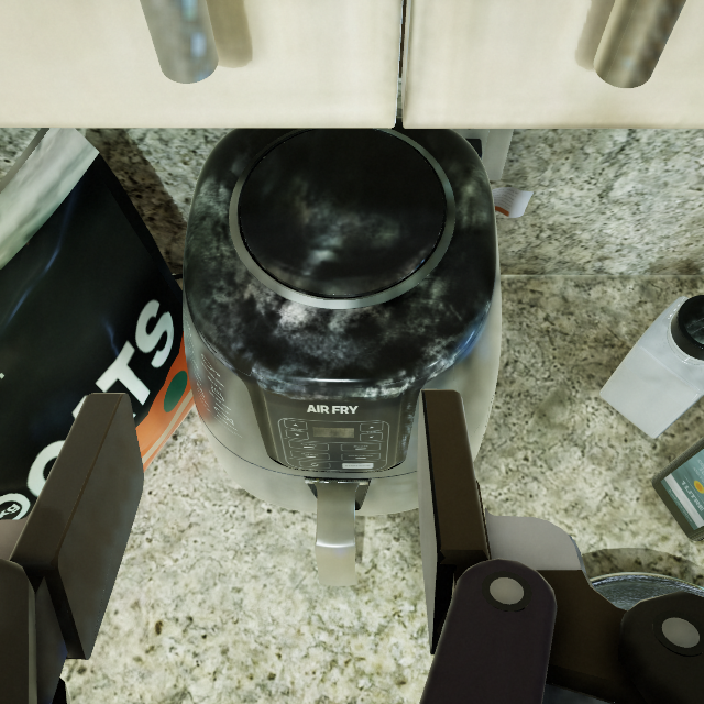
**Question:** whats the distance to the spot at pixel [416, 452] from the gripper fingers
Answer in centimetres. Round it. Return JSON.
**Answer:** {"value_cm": 44}

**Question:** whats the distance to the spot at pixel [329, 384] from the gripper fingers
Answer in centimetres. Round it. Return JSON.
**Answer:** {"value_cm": 34}

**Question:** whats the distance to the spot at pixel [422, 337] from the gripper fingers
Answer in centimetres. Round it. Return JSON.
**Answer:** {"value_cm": 35}

